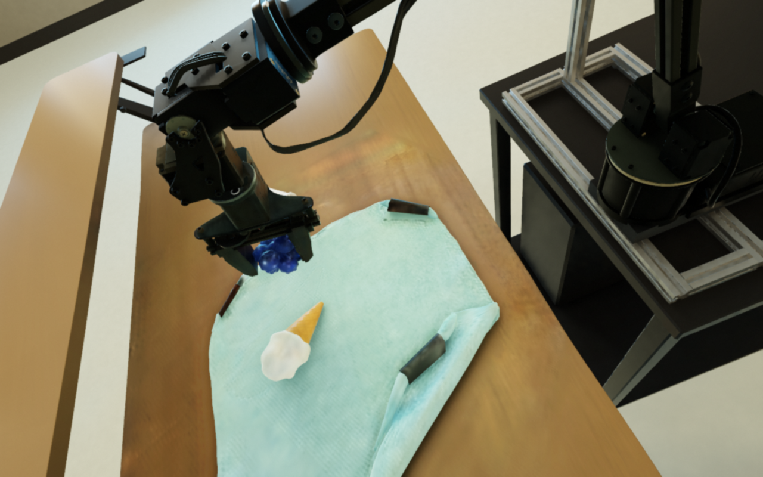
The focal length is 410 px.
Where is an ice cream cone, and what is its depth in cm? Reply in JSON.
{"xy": [287, 351], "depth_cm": 38.1}
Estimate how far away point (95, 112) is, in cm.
54.9
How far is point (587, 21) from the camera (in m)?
0.543
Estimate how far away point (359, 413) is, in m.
0.372
